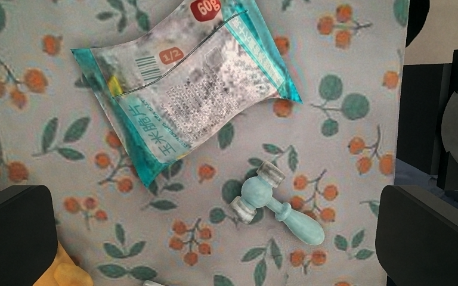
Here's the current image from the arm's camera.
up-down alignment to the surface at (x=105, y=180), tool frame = 0.099 metres down
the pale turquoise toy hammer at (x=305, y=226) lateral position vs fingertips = 0.098 metres right
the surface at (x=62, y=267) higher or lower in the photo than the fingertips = lower
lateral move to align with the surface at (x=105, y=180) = 0.156 metres left
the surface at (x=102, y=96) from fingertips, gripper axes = 0.141 metres left, then 0.010 metres up, then 0.274 metres forward
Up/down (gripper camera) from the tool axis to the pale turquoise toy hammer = down
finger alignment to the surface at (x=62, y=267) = 0.198 metres left, then 0.194 metres down
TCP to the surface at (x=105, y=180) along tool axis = 0.295 metres
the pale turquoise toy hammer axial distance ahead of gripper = 0.264 metres
